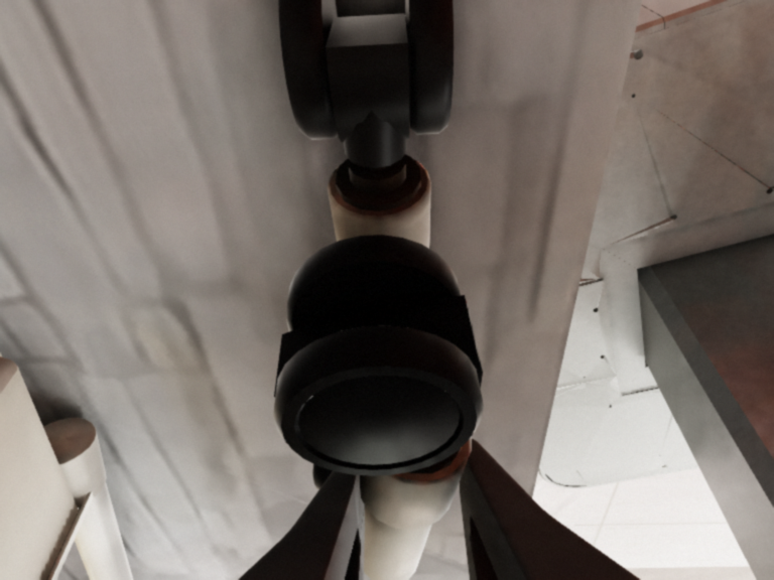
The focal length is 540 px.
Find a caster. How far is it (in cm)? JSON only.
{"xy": [371, 84], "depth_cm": 8.2}
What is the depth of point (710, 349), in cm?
35.8
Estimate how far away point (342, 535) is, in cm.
8.0
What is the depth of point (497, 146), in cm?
12.1
